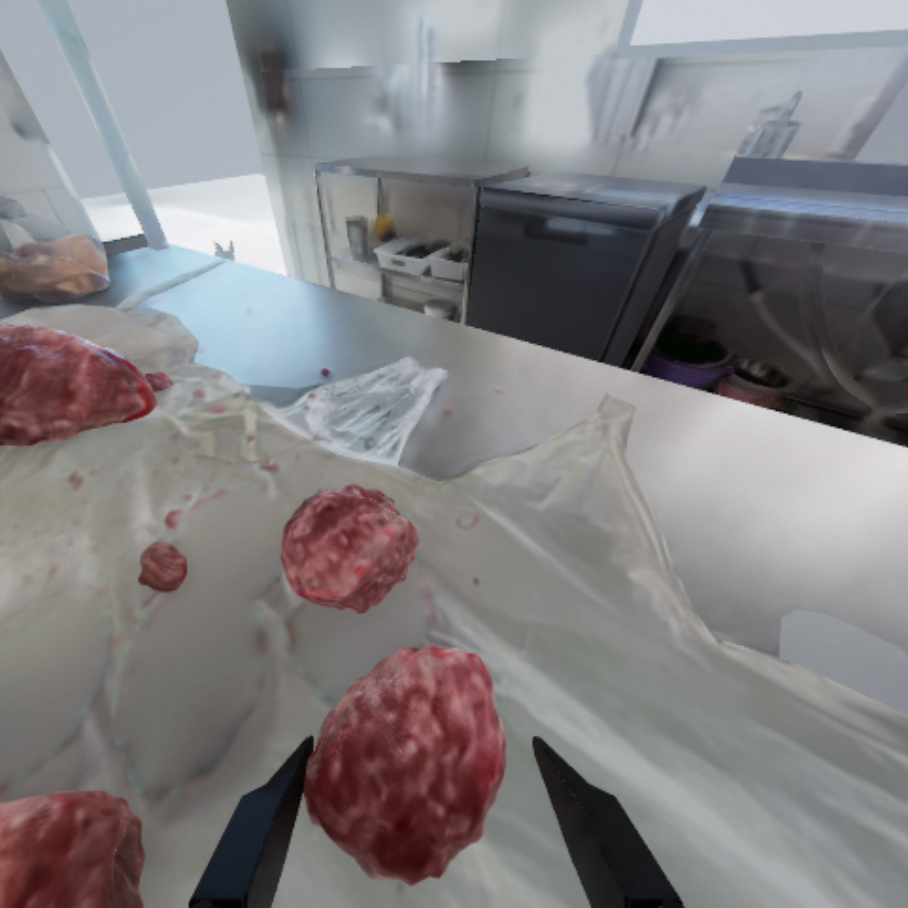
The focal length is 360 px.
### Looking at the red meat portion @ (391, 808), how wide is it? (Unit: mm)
Approximately 69 millimeters.

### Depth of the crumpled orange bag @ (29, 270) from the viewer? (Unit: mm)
Close to 519 millimeters.

